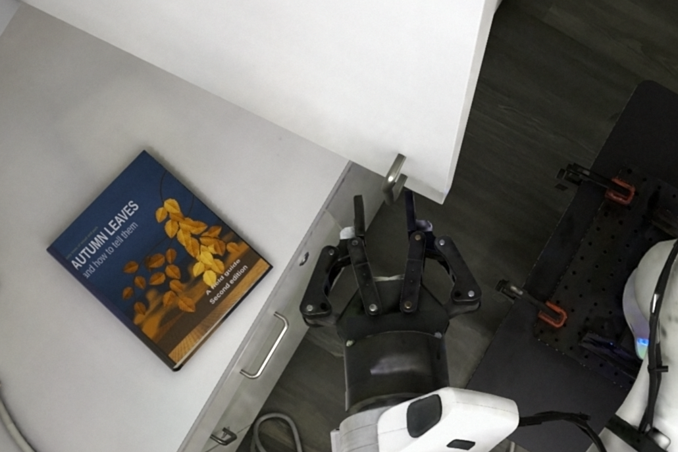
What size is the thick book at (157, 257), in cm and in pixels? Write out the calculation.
Physical size ≈ 24.4 cm
Opposite edges: (95, 198), (224, 320)
Size in the image = √((224 - 95)² + (320 - 198)²) = 178 px
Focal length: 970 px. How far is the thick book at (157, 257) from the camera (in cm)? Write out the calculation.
Depth = focal length · physical size / size in the image = 970 · 24.4 / 178 = 133.0 cm
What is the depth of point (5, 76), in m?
1.396
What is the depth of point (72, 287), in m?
1.366
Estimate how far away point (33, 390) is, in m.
1.353
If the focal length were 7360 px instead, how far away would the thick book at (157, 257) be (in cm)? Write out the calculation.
Depth = focal length · physical size / size in the image = 7360 · 24.4 / 178 = 1008.9 cm
